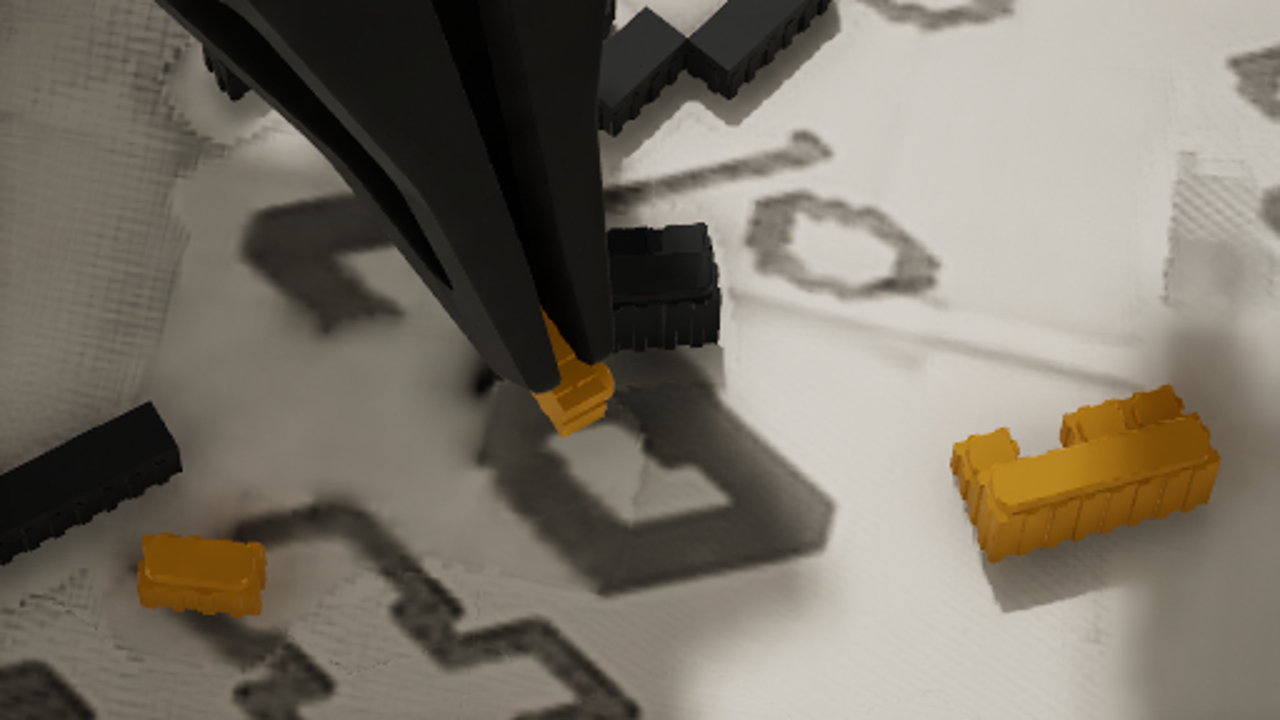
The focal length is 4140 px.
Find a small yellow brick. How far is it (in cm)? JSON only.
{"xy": [226, 583], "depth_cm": 49.9}
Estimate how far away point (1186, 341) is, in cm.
52.5
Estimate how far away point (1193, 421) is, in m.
0.51
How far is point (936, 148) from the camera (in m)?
0.54
